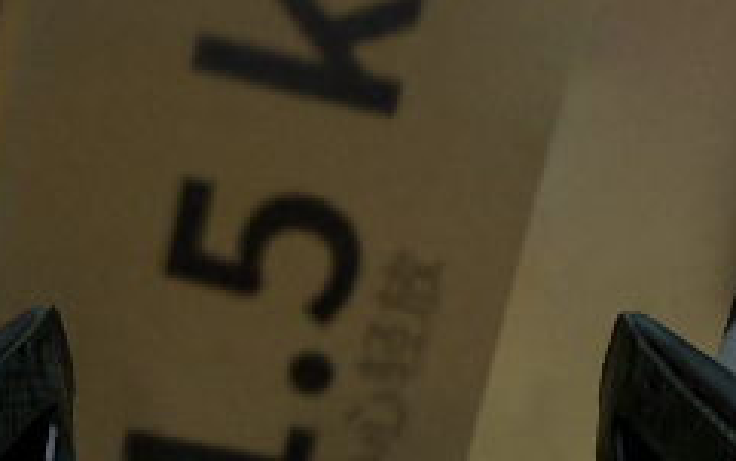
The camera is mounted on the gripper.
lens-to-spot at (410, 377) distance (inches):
5.8
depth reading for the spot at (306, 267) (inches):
5.6
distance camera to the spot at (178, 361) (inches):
5.6
